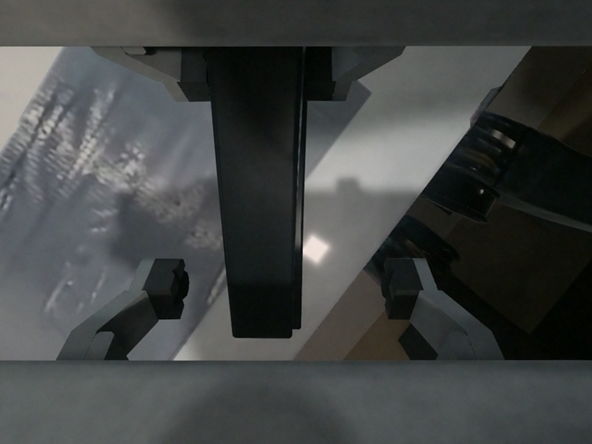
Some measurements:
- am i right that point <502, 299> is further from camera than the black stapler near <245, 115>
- yes
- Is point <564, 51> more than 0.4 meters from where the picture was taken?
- yes
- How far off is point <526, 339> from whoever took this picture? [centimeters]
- Somewhere near 46.2 centimeters.
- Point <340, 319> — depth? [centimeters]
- It's about 104.5 centimeters away.
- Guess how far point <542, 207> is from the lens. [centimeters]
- 45.2 centimeters, roughly.
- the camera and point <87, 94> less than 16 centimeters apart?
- no
